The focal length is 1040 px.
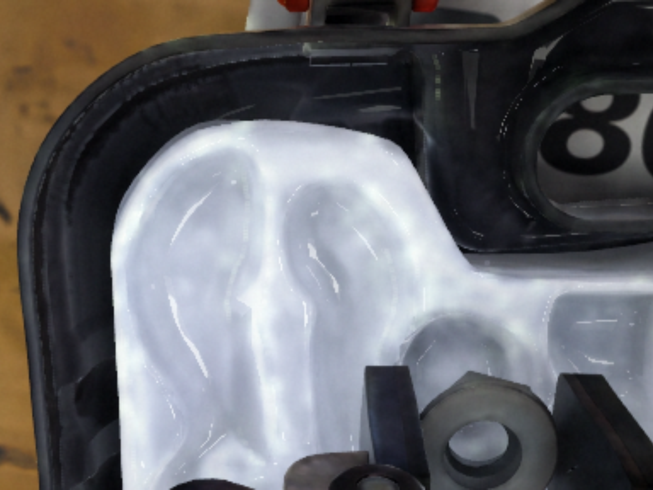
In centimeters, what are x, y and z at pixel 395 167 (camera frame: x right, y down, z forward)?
(1.2, -1.3, 17.4)

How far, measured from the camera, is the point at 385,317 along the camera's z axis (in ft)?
0.610

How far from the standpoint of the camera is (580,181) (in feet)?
0.720

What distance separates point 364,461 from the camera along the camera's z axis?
0.467ft

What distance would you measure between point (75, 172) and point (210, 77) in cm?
3.1

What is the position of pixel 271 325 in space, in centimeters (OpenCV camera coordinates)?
(-1.0, 1.4, 18.1)

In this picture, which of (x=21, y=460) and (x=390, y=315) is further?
(x=21, y=460)

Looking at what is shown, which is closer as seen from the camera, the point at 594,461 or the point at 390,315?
the point at 594,461

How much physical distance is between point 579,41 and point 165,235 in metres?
0.080

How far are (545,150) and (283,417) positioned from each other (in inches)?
3.17

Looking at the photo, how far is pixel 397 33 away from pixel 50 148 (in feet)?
0.196

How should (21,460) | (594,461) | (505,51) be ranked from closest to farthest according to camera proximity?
(594,461) → (505,51) → (21,460)

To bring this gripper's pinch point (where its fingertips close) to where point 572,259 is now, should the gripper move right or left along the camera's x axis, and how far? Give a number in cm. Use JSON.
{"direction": "right", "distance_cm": 2.4}

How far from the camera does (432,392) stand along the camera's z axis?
195mm

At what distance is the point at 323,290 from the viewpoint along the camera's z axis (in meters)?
0.185

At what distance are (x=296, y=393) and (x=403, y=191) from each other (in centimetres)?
4.1

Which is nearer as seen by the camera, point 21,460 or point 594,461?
point 594,461

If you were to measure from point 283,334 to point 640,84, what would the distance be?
73 millimetres

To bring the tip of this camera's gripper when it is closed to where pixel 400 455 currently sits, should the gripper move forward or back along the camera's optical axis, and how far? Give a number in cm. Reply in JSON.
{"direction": "back", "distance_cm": 3.4}

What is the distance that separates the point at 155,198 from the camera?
177 mm

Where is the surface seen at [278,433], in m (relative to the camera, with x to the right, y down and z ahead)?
(-0.009, 0.034, 0.185)

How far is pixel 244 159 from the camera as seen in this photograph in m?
0.179

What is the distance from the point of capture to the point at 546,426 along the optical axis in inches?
6.42

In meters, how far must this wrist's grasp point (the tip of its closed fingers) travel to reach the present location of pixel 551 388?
0.018

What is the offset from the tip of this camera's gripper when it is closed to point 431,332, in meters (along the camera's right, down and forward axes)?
(-0.006, -0.013, 0.019)

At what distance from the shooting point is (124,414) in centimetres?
18.6

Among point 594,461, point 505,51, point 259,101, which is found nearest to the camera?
point 594,461
